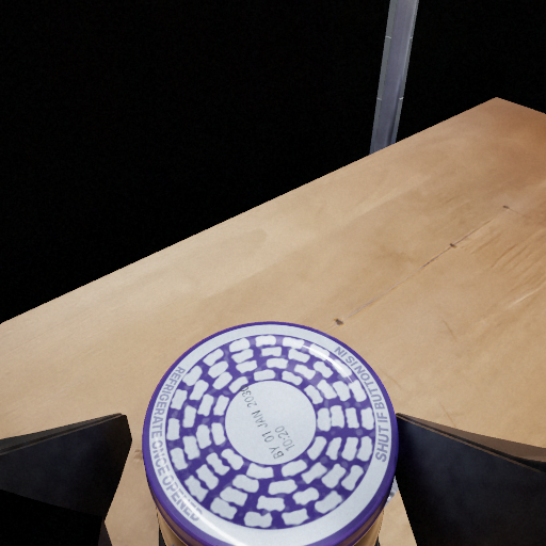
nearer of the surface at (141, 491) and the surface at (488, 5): the surface at (141, 491)
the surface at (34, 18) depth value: 47.0 cm
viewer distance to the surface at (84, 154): 58.1 cm
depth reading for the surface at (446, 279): 35.0 cm
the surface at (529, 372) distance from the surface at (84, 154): 54.6 cm
